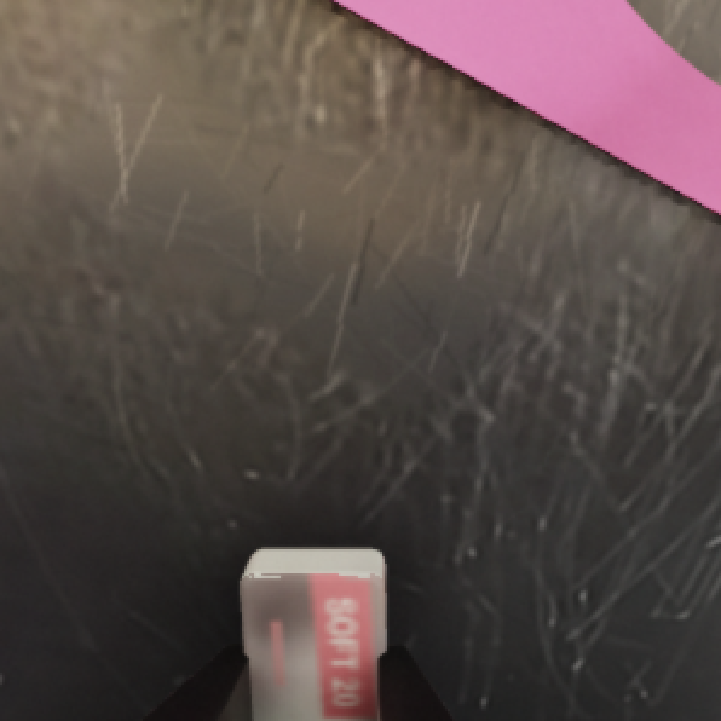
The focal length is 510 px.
In camera coordinates, the eraser at (330, 681) has a depth of 7.0 cm.
distance from point (235, 37) to the eraser at (330, 681) is roughly 9.5 cm
Point (591, 548) is at a depth of 8.9 cm.
